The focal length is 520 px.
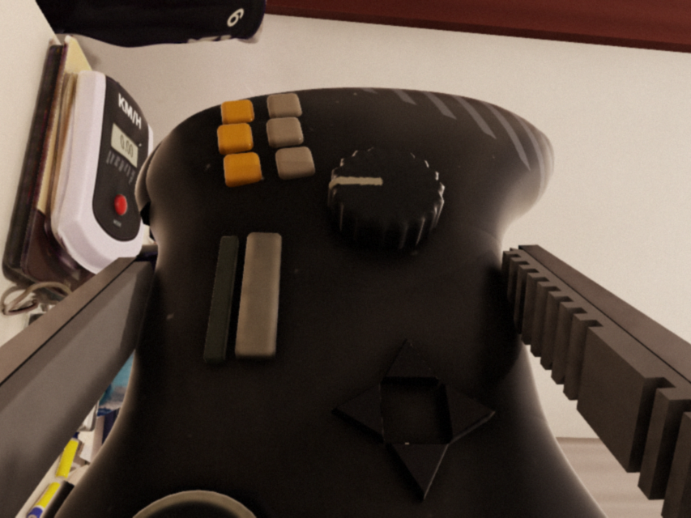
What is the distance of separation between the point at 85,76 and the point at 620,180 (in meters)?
0.95

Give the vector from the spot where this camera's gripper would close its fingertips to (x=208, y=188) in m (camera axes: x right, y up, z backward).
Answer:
(-0.024, 0.019, -0.002)

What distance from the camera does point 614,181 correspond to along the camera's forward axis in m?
1.01

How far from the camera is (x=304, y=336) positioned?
0.08m

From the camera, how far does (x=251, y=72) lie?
95.2cm

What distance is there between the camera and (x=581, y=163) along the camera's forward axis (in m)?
1.01

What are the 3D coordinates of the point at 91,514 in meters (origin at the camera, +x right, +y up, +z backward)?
(-0.033, -0.034, -0.066)

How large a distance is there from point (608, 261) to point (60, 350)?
103.8 centimetres

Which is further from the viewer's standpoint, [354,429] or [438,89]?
[438,89]

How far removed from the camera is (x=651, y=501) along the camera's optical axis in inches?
32.35

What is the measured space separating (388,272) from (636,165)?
1.10 m

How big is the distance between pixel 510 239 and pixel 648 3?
0.60m

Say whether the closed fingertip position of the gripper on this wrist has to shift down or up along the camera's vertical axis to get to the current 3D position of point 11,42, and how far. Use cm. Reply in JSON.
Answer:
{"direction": "up", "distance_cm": 15.6}

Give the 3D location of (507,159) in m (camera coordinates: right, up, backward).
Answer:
(0.037, 0.023, -0.120)

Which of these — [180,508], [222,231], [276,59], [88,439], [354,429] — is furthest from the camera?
[276,59]

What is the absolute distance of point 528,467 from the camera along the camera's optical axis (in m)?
0.07

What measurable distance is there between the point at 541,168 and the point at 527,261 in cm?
4.8

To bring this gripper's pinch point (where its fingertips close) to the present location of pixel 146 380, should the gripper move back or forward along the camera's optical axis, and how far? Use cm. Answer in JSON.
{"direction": "back", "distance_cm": 2.1}

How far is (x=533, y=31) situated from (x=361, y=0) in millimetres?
344

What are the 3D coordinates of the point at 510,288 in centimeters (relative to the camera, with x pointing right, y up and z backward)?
(2.9, -0.5, -9.4)

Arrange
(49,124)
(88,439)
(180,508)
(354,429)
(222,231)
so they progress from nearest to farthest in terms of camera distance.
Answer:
(180,508), (354,429), (222,231), (49,124), (88,439)

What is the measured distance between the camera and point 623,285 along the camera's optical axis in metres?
0.96

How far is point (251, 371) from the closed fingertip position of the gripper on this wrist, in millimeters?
27

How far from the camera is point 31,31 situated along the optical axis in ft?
1.25

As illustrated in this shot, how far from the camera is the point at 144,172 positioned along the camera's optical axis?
113mm

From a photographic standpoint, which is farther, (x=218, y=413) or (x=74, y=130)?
(x=74, y=130)

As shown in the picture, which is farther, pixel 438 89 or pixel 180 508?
pixel 438 89
